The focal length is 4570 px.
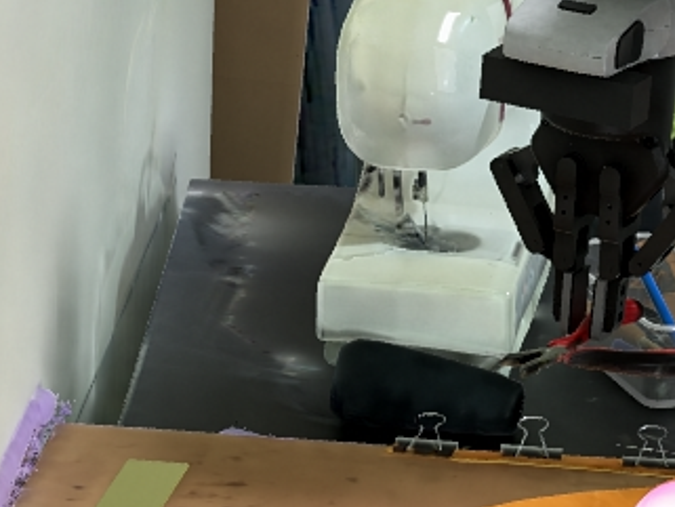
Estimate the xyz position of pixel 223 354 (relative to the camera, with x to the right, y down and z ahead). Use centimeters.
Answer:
(-7.0, 6.2, 281.0)

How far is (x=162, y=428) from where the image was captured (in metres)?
2.695

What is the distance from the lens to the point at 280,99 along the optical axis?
10.753ft

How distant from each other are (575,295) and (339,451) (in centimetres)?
16.2

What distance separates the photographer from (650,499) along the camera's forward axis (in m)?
2.199

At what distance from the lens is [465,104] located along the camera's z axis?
2.705 m

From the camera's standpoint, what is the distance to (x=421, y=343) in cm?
273.9

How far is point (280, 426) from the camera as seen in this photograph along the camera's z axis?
8.872 ft

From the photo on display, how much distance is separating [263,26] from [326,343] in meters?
0.529

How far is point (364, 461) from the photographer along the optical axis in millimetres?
2598

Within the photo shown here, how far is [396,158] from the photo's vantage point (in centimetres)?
272.9

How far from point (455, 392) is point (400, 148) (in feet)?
0.497

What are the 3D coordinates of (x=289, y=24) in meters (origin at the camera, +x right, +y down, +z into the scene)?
(-0.034, -0.163, 3.258)

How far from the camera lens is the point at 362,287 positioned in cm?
273.1

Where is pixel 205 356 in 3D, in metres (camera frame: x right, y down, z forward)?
(-0.081, 0.063, 2.805)
